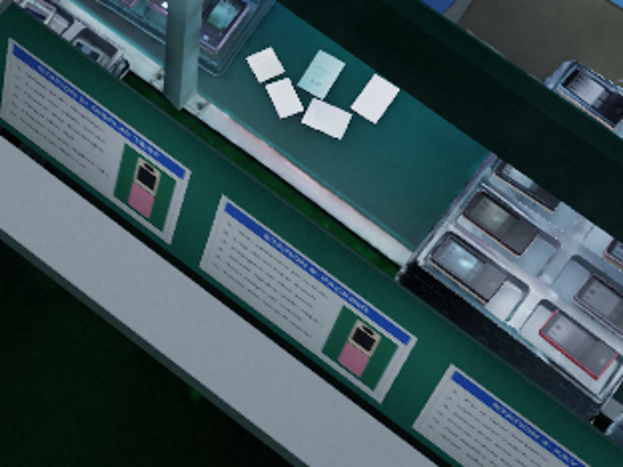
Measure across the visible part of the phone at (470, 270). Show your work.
Real size: about 10.8 cm
Edge pixels: (437, 245), (497, 291)
Apparent size = sqrt((497 - 437)^2 + (291 - 245)^2) = 76 px
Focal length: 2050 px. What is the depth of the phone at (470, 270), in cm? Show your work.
Depth = focal length * real size / apparent size = 2050 * 10.8 / 76 = 291.3 cm
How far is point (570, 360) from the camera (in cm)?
296.3
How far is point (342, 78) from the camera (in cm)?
332.4
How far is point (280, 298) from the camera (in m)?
2.640
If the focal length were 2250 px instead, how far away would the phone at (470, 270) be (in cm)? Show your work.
Depth = focal length * real size / apparent size = 2250 * 10.8 / 76 = 319.7 cm
